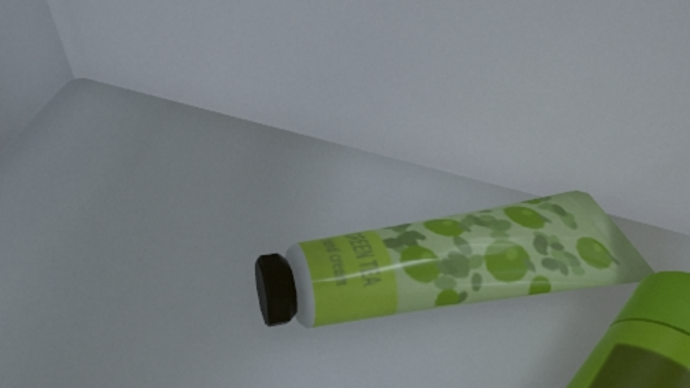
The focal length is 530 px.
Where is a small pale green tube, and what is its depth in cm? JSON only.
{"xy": [406, 270], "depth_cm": 14.3}
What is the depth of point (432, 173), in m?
0.193
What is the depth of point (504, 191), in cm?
18.7
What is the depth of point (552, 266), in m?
0.152
